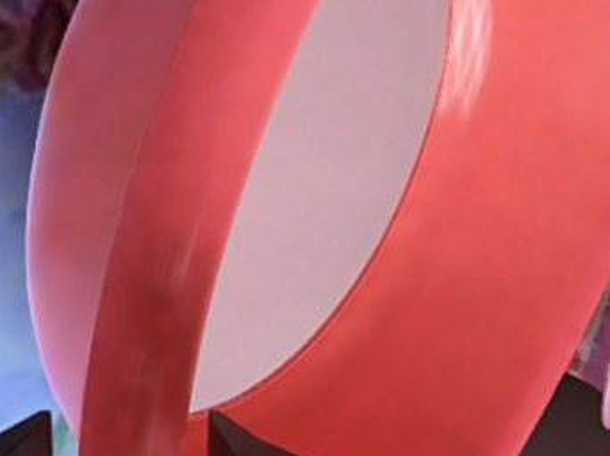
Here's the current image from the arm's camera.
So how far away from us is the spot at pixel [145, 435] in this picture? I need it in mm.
Approx. 139 millimetres
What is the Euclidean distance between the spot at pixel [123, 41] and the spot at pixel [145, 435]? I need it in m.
Approx. 0.089 metres
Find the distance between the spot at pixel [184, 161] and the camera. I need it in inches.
Approx. 4.8 inches
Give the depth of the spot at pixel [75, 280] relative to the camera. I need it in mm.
Approx. 184 millimetres
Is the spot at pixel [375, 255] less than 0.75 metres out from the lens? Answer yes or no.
Yes
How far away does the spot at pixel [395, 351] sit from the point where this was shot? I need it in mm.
Approx. 430 millimetres
